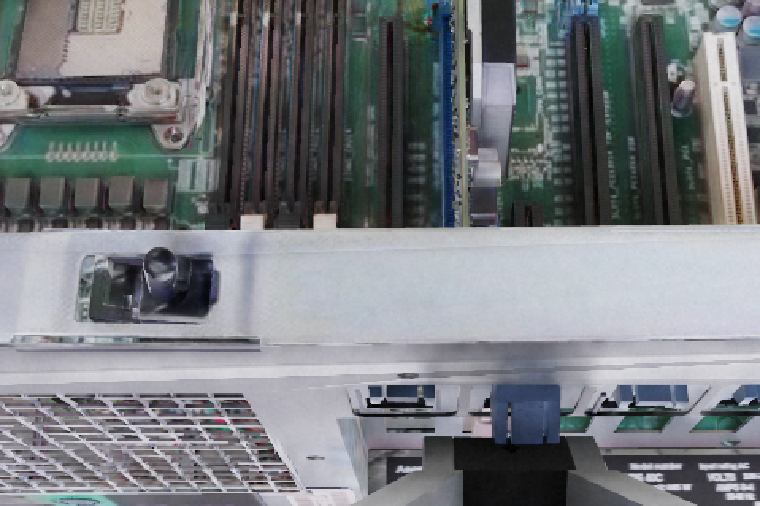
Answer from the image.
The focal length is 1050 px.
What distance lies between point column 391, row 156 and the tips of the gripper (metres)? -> 0.159 metres
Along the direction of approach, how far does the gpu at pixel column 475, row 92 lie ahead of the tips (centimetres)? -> 9.1 centimetres
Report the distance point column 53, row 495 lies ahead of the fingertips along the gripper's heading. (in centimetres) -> 6.8 centimetres
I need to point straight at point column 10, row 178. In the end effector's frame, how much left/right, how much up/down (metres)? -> 0.140 metres left / 0.032 metres up
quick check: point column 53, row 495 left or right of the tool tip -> Left
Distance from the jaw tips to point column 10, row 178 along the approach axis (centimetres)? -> 14.6 centimetres
